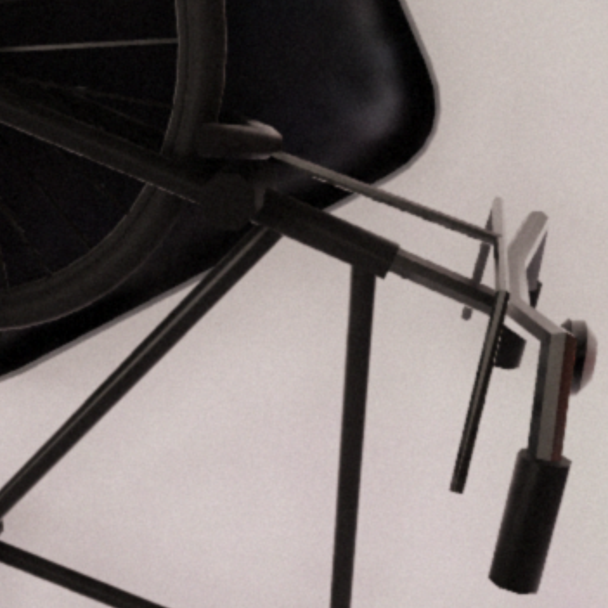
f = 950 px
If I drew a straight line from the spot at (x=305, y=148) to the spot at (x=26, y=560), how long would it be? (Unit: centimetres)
7
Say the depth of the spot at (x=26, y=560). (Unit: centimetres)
13
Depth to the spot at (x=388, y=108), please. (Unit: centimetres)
12
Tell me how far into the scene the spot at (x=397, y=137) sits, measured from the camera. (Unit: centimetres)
12
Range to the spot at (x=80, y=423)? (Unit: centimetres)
12
